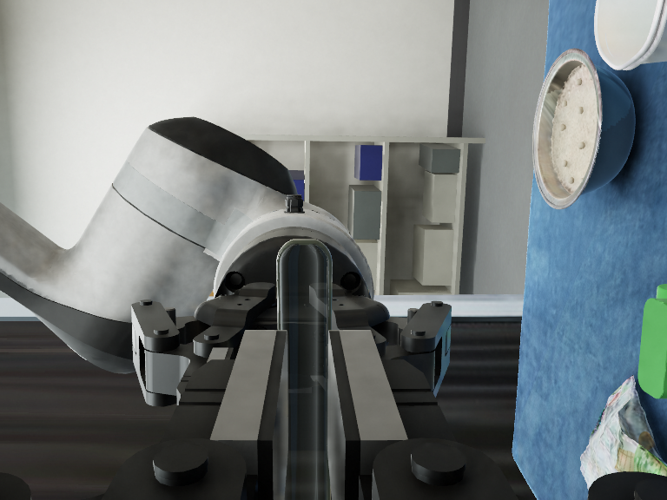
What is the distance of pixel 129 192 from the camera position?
1.256 feet

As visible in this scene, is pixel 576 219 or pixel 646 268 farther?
pixel 576 219

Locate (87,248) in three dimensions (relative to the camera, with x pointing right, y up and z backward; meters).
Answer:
(-0.158, 0.001, -0.391)

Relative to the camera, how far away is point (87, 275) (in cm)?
38.4

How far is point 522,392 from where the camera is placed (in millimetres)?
747

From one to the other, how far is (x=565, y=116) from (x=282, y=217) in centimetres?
35.6

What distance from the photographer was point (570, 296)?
62.2 centimetres

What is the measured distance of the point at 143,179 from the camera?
38.0cm

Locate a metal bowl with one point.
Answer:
(602, 134)

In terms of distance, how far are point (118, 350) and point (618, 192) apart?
16.45 inches

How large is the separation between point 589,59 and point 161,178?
1.122 feet

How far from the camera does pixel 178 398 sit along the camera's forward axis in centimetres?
17.1

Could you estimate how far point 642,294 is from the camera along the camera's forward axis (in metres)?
0.495

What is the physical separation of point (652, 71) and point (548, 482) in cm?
42.5

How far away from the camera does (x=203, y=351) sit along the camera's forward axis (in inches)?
7.88

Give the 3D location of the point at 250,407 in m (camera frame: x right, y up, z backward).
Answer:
(-0.010, -0.018, -0.072)

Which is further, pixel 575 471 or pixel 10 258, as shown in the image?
pixel 575 471

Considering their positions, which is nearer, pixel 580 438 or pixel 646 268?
pixel 646 268
